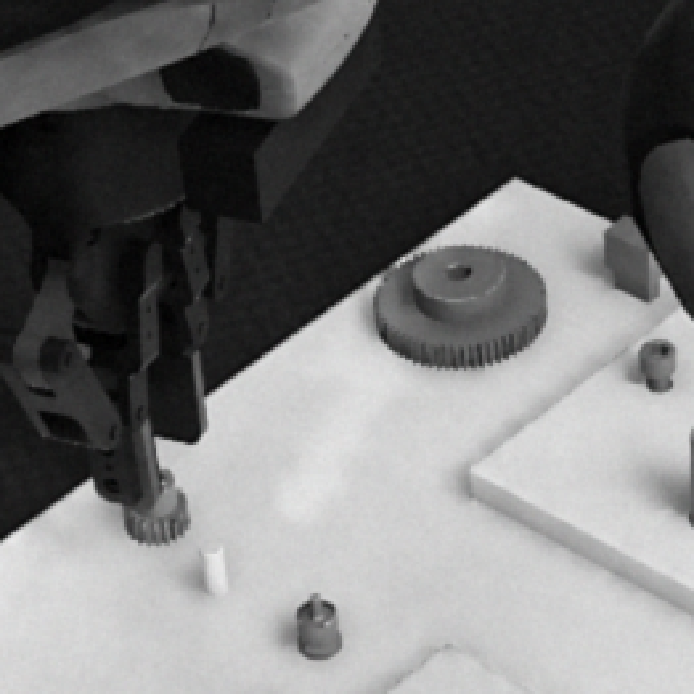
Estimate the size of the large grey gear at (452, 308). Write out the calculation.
Actual size ≈ 6.1 cm
Edge pixels: (376, 316), (545, 299)
Apparent size = √((545 - 376)² + (316 - 299)²) = 170 px
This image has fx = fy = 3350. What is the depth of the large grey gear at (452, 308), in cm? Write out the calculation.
Depth = focal length · actual size / apparent size = 3350 · 6.1 / 170 = 120.2 cm
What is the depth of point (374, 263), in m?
1.270
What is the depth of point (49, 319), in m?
1.041
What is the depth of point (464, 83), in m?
1.356
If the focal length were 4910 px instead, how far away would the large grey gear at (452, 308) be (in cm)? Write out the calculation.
Depth = focal length · actual size / apparent size = 4910 · 6.1 / 170 = 176.2 cm
